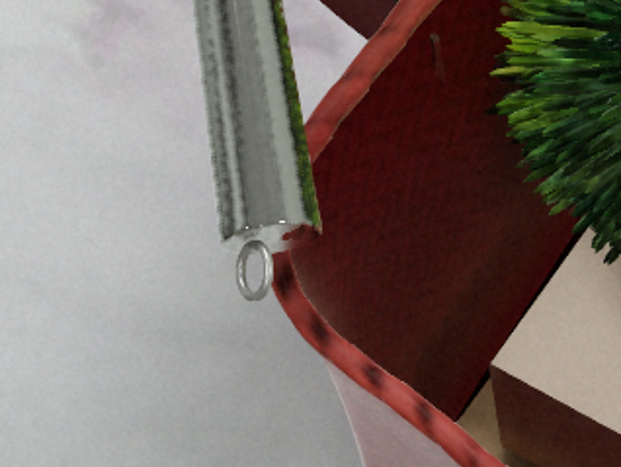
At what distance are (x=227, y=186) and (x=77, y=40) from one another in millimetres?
299

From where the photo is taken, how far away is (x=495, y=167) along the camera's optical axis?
2.115 feet

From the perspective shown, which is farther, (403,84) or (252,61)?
(403,84)

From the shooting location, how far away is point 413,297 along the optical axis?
2.082 feet

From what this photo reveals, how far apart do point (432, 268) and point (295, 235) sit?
0.127 m

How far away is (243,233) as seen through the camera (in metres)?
0.509

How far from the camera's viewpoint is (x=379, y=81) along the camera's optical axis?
58.1 centimetres

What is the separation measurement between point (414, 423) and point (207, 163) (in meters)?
0.255

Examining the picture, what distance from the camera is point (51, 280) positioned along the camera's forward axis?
75.7 centimetres

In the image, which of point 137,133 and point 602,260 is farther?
point 137,133

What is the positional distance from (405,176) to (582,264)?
0.177 feet

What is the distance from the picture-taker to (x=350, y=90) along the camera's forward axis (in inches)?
22.52

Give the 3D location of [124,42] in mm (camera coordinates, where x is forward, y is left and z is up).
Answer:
(798, 58, 59)

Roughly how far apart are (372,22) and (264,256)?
119 millimetres

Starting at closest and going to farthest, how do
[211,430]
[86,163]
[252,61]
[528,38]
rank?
[252,61]
[528,38]
[211,430]
[86,163]

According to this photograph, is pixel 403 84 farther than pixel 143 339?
No

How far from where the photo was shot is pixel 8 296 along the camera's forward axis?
0.756 meters

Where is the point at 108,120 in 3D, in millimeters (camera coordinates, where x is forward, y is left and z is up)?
(784, 61, 34)

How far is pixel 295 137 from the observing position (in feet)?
1.690

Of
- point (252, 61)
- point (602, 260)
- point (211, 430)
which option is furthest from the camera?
point (211, 430)

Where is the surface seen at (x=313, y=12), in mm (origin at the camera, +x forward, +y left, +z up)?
(794, -1, 68)

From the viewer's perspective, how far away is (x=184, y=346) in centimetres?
73.9
